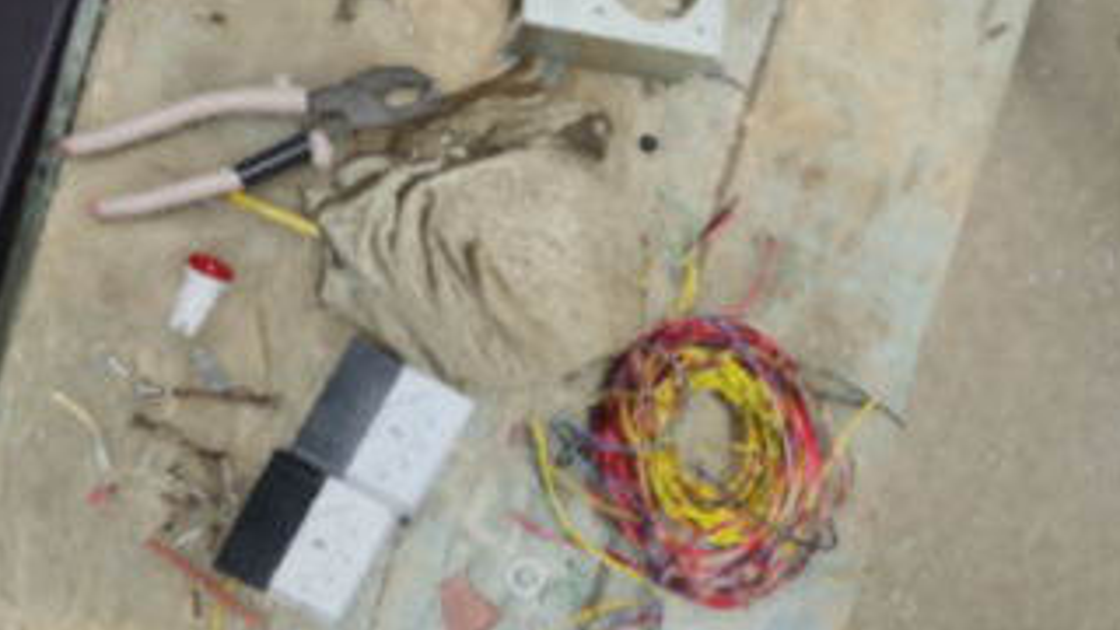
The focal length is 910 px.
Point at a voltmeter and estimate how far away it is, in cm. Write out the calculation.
Pixel: (372, 393)
Endpoints: (320, 395), (442, 465)
Apparent size = sqrt((442 - 320)**2 + (465 - 395)**2) = 141 px
Actual size ~ 8.8 cm
Depth = focal length * actual size / apparent size = 910 * 8.8 / 141 = 56.8 cm
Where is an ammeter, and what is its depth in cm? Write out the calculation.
Pixel: (271, 544)
Endpoints: (245, 507), (370, 573)
Apparent size = sqrt((370 - 245)**2 + (573 - 507)**2) = 141 px
Actual size ~ 8.9 cm
Depth = focal length * actual size / apparent size = 910 * 8.9 / 141 = 57.4 cm
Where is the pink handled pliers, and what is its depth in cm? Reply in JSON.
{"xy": [376, 82], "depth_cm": 58.5}
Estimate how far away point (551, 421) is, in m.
0.66
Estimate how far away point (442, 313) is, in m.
0.59
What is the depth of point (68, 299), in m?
0.56
